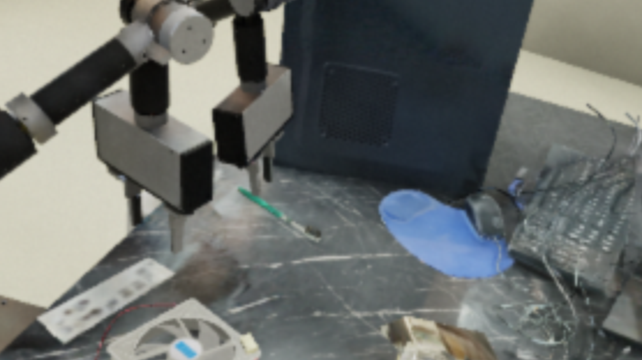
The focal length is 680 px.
| d(the dark desktop computer case @ [363, 19], the grey computer fan @ [183, 356]) (metres) | 0.56 |
| the grey computer fan @ [183, 356] camera distance (metres) | 0.77 |
| sensor-to-spot at pixel [389, 208] distance (metres) | 1.10 |
| the dark desktop computer case @ [363, 19] distance to camera (metres) | 1.03 |
